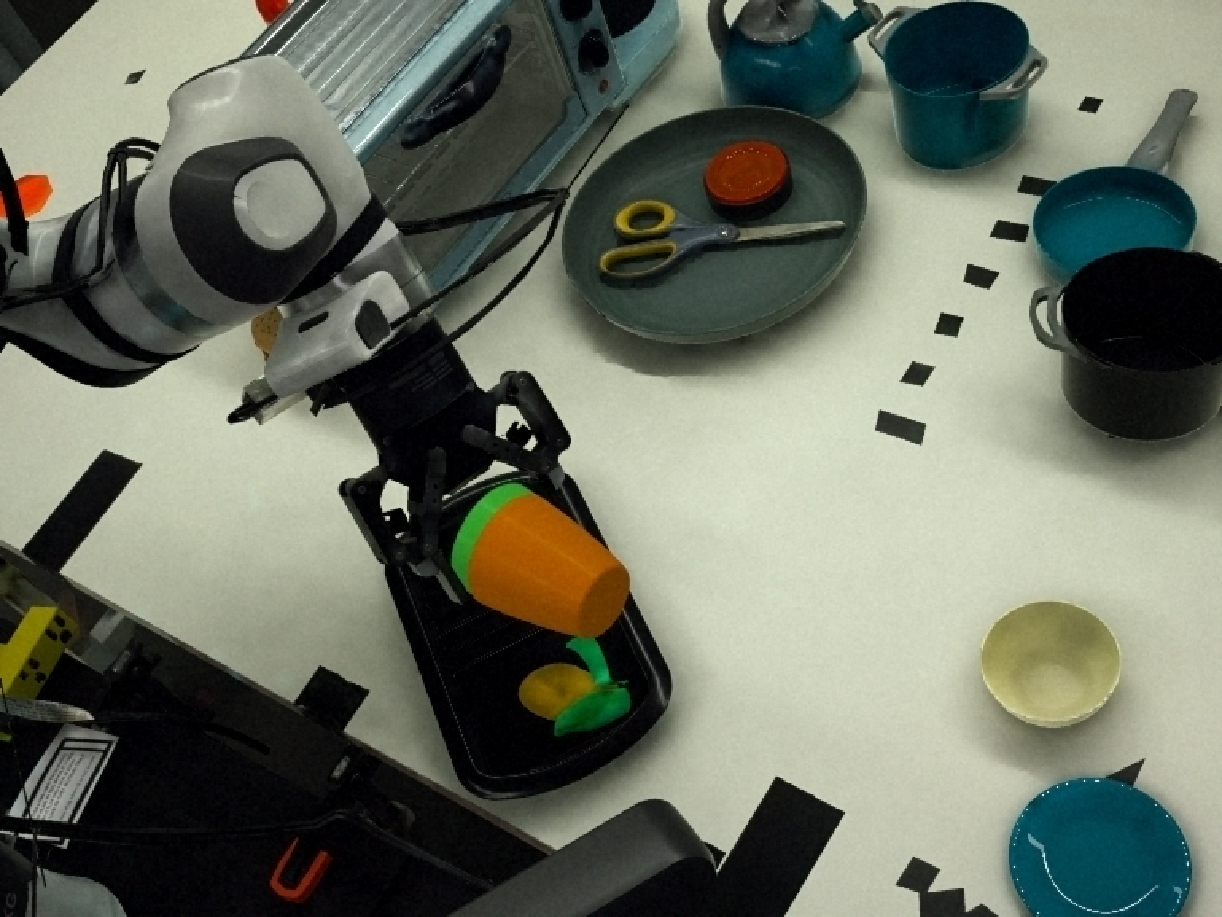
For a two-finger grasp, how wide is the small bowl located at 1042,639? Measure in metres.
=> Around 0.083 m.
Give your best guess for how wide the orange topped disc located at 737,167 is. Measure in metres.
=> Around 0.072 m.
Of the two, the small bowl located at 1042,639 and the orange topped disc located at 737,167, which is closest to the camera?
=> The small bowl.
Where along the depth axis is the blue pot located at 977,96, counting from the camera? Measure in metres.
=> Around 1.120 m.
